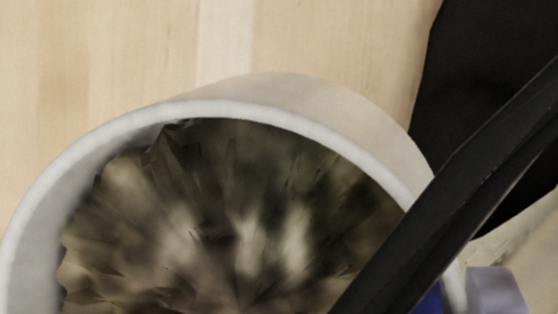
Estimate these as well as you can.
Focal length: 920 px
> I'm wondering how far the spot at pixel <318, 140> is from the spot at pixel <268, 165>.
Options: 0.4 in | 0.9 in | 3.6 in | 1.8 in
0.9 in
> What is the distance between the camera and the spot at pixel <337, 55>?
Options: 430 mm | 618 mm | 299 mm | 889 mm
430 mm
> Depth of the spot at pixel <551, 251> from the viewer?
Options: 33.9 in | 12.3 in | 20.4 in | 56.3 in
12.3 in
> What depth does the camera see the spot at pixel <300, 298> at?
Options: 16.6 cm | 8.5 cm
16.6 cm
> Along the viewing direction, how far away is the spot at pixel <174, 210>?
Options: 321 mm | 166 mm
166 mm
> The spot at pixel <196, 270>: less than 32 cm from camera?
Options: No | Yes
Yes
